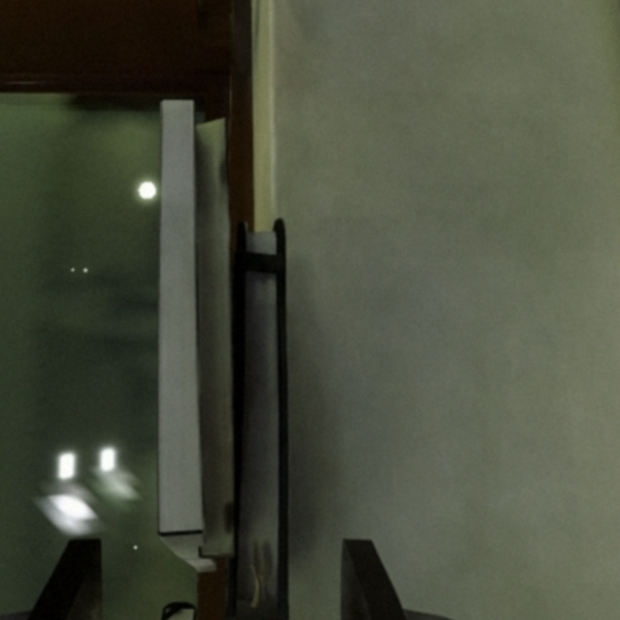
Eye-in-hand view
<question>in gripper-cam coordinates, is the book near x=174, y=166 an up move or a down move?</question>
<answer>up</answer>
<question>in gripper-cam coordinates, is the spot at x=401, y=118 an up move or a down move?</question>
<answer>up</answer>
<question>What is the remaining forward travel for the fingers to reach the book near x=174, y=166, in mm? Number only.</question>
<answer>39</answer>
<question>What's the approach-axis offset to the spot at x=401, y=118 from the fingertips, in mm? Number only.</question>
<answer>167</answer>
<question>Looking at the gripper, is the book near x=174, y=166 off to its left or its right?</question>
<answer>left</answer>
